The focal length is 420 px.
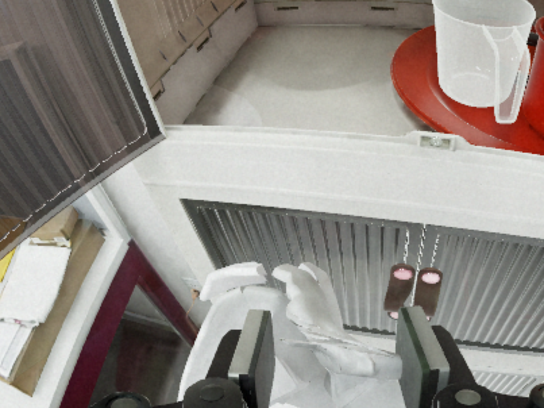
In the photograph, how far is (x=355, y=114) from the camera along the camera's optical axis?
0.344 metres

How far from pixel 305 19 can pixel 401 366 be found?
18.35 inches

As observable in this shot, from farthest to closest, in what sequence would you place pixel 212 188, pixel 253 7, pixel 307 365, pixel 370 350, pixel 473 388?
pixel 253 7 > pixel 212 188 > pixel 307 365 > pixel 370 350 > pixel 473 388

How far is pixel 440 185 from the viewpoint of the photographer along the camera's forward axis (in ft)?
0.808

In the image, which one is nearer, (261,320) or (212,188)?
(261,320)

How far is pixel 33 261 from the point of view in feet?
3.033

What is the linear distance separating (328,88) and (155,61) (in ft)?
0.517

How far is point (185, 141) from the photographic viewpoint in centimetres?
28.7

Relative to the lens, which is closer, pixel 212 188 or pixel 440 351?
pixel 440 351

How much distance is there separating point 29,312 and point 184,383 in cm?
85.2

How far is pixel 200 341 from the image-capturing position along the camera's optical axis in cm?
15.0

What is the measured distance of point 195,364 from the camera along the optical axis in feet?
0.501

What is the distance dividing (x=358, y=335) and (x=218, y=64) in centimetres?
33.2

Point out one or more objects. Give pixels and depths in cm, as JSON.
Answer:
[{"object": "white sheet", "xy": [26, 283], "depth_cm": 87.9}, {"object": "long cardboard box", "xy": [27, 378], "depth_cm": 76.8}, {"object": "clear plastic measuring cup", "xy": [483, 56], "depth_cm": 26.7}]

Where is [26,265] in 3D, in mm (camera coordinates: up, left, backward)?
(-136, 620, -920)

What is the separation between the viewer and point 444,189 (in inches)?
9.74

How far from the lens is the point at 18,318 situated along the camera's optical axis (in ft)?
2.652

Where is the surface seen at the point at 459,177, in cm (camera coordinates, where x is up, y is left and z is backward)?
(1.8, -11.3, -23.6)
